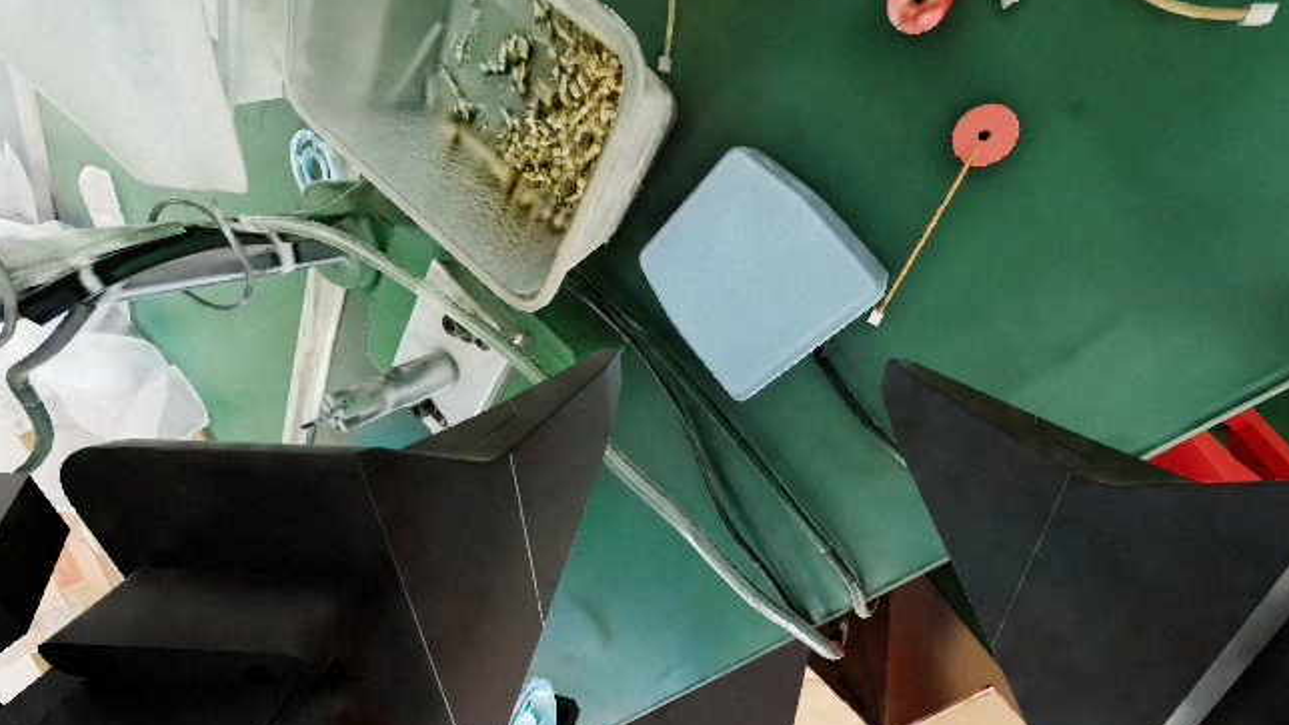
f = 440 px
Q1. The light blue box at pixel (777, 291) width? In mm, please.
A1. 88 millimeters

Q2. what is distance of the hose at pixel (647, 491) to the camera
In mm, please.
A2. 192 millimeters

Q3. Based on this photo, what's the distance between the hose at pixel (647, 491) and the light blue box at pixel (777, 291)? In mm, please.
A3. 102 millimeters

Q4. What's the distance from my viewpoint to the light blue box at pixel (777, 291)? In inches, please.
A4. 6.9 inches

